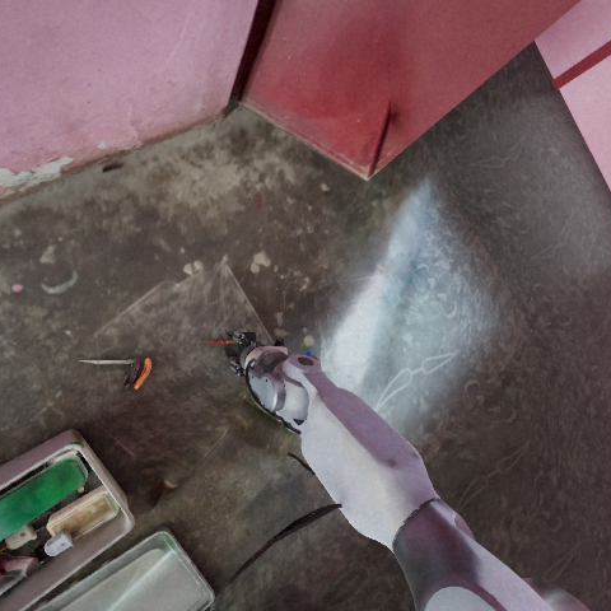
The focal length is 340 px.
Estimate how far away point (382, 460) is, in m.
0.347
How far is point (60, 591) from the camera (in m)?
0.608
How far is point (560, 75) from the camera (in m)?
1.535
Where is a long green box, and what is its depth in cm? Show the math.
Pixel: (55, 479)
Edges: (0, 495), (21, 526)
Size in pixels = √((21 - 0)² + (526 - 495)²) = 37 px
Physical size ≈ 6.3 cm
Distance from the camera = focal length · physical size / size in pixels = 340 · 6.3 / 37 = 57.9 cm
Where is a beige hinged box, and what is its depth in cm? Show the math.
Pixel: (96, 503)
Edges: (72, 501), (91, 531)
Size in pixels = √((91 - 72)² + (531 - 501)²) = 36 px
Physical size ≈ 6.4 cm
Distance from the camera = focal length · physical size / size in pixels = 340 · 6.4 / 36 = 60.4 cm
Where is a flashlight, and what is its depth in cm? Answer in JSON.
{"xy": [18, 568], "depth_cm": 55.2}
